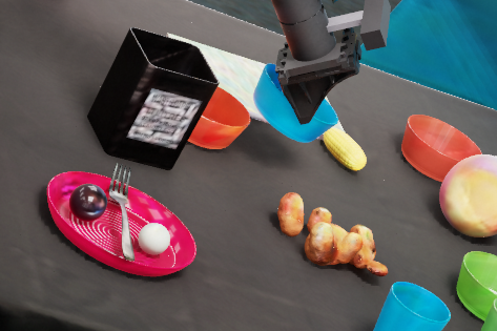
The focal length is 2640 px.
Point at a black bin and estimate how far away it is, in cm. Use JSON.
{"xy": [164, 76], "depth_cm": 314.6}
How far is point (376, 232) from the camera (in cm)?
335.7
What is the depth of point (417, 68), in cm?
426.5
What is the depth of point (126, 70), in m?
3.18
